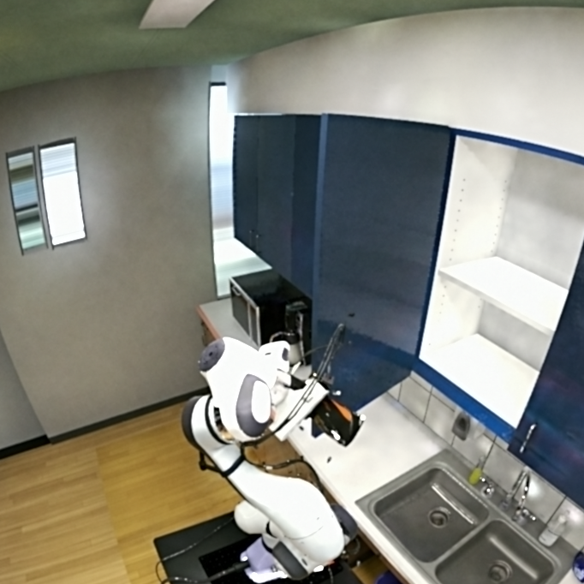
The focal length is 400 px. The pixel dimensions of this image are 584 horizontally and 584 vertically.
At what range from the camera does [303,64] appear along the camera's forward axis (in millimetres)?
1577

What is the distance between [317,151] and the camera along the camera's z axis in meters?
1.568

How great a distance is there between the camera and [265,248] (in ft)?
7.326

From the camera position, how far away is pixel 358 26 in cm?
121.5

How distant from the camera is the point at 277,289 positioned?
8.251 feet

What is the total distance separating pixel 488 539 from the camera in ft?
4.261

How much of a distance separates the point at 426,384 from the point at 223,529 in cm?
113.8

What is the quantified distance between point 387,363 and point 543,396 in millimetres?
484

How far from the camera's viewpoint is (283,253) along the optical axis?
2.039 m

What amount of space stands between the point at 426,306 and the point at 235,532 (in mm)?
1115

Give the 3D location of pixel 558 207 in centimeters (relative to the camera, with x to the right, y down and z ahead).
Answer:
(81.3, -29.0, 101.7)

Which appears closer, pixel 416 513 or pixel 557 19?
pixel 557 19

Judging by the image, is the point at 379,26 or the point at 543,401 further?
the point at 379,26

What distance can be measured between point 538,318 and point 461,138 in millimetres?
539

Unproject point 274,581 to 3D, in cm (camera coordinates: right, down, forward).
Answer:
(-10.7, 99.9, 113.0)

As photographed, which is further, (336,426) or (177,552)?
(177,552)

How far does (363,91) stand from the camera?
1.271 meters
